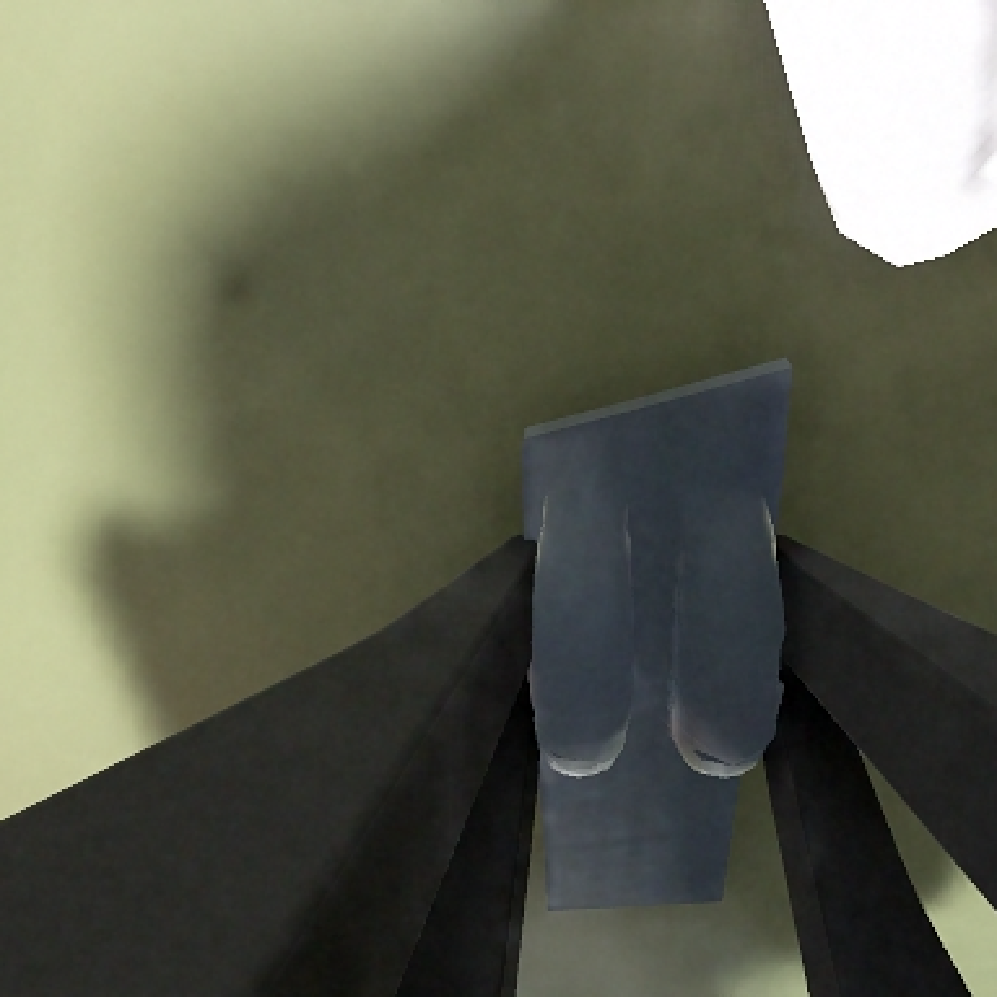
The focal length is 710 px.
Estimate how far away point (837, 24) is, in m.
0.045
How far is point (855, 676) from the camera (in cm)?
5.0
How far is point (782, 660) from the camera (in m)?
0.067
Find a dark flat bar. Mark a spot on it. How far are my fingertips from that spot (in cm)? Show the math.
Where the fingertips would meet: at (647, 584), depth: about 8.1 cm
Dark flat bar: at (637, 652), depth: about 8.0 cm
Ahead = object depth - fingertip depth = 8.0 - 8.1 = -0.1 cm
Right of the fingertips: about -0.1 cm
Down from the fingertips: about 0.8 cm
Straight-line distance = sqrt(ahead^2 + right^2 + down^2) = sqrt((-0.1)^2 + (-0.1)^2 + 0.8^2) = 0.8 cm
